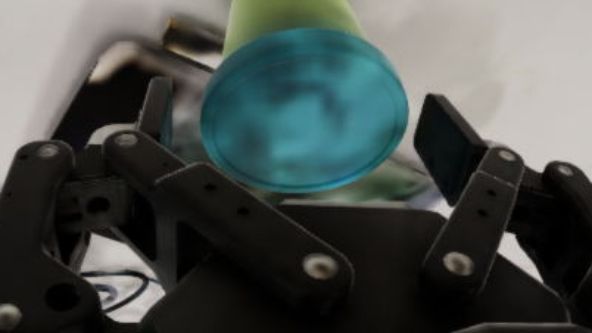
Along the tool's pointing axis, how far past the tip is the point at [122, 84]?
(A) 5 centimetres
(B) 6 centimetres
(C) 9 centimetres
(B)
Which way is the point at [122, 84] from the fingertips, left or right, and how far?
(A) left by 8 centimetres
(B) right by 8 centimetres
(A)
